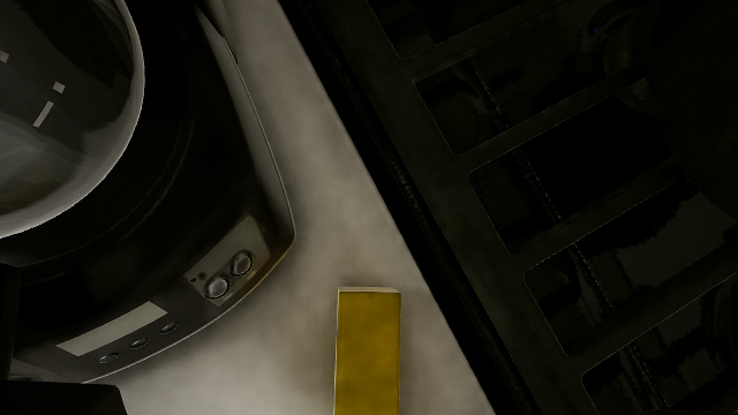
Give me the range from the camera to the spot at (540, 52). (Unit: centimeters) 25.7 centimeters.
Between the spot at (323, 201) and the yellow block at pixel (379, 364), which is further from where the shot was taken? The spot at (323, 201).
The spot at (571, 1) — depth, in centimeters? 19.2 centimeters.
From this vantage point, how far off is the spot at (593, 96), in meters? 0.182 meters.
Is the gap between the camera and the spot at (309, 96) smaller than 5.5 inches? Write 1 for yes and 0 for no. 0
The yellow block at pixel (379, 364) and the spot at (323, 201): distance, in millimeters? 84 millimeters.
